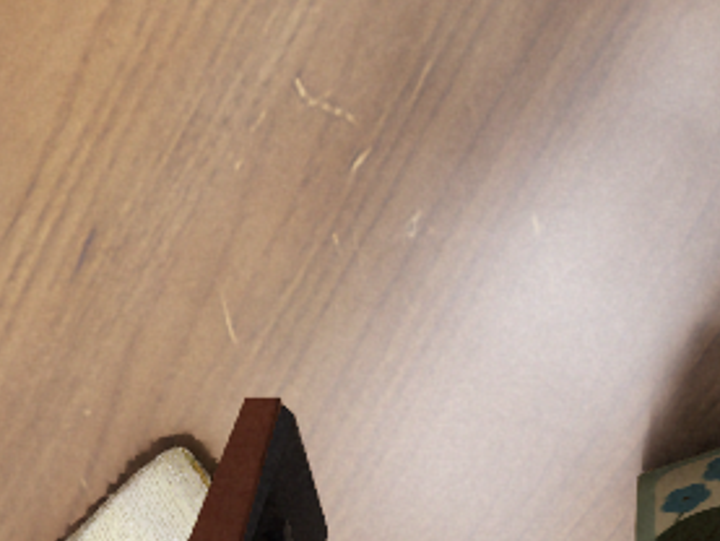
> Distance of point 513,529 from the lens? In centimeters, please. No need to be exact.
Roughly 30 centimeters.
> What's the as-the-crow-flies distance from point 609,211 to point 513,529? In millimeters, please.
Best guess: 104 millimeters.
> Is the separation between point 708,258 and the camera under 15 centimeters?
nope
